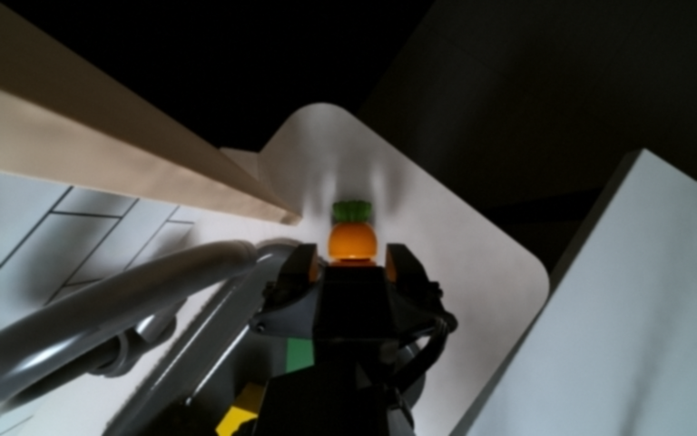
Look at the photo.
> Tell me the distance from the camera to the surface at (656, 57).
~82.1 cm
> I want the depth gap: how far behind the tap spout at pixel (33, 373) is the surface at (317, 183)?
~14.4 cm
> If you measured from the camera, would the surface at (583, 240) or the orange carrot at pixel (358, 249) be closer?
The orange carrot at pixel (358, 249)
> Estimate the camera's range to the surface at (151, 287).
~9.7 cm
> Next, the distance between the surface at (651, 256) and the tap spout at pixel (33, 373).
~54.6 cm
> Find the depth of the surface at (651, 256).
~33.7 cm
